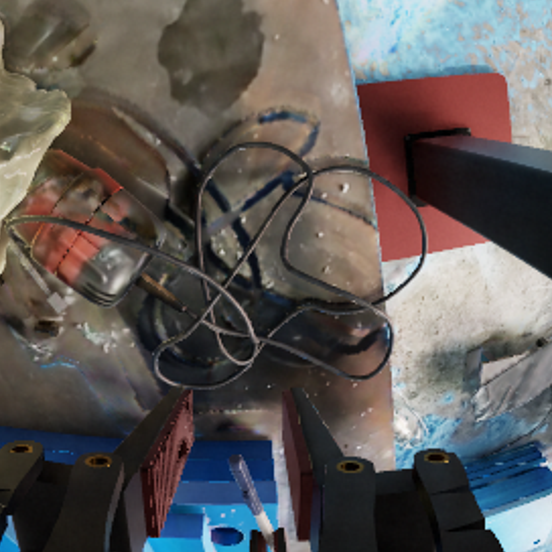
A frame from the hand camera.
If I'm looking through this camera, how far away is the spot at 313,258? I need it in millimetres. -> Roughly 403 millimetres.
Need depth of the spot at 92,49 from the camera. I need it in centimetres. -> Roughly 32.2 centimetres.
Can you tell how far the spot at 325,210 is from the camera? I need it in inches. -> Somewhere near 15.2 inches.
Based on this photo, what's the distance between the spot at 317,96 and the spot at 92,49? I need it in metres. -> Close to 0.200 metres.
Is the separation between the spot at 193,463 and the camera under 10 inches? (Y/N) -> N
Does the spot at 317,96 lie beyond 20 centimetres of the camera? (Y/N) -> Y
